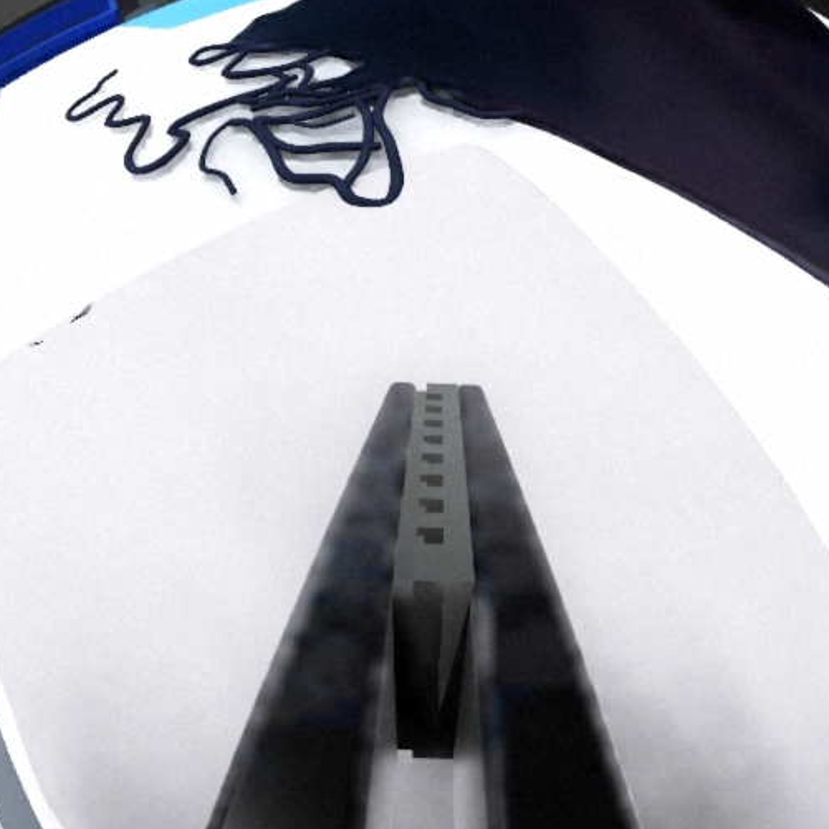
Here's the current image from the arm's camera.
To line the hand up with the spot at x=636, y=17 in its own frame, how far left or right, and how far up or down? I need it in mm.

Right: 90 millimetres; up: 133 millimetres.

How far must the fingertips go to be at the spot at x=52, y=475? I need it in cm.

~8.8 centimetres.

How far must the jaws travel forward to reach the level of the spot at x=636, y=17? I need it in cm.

~16.3 centimetres.

